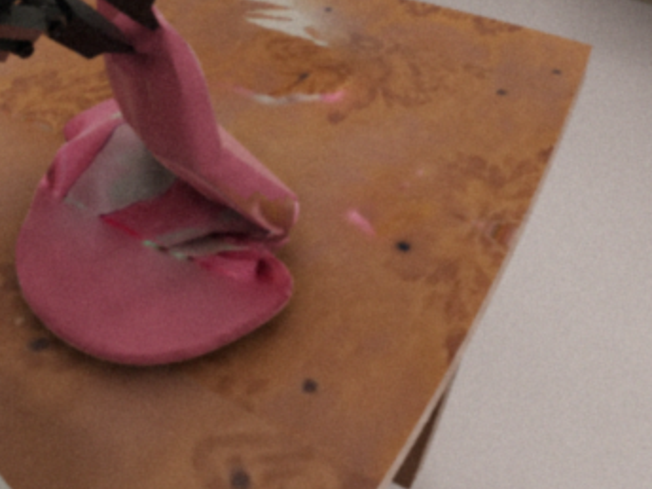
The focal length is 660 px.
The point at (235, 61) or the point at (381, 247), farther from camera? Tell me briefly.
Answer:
It would be the point at (235, 61).
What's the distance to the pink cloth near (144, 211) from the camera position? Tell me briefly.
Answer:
About 0.32 meters from the camera.
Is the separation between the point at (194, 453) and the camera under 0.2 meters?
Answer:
no
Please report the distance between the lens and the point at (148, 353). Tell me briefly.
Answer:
Estimated at 0.28 meters.
